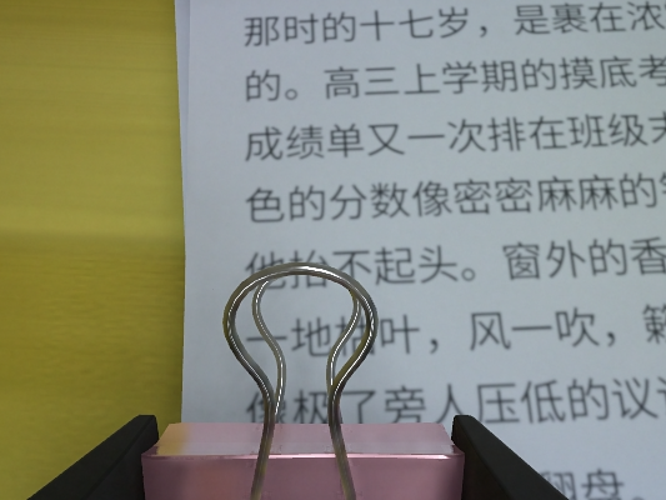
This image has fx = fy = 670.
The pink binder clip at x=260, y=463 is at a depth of ten centimetres.
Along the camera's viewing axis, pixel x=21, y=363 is eighteen centimetres out.
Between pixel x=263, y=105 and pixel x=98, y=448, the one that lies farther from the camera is pixel x=263, y=105.
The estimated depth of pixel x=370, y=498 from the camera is ten centimetres.
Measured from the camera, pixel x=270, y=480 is ten centimetres away.
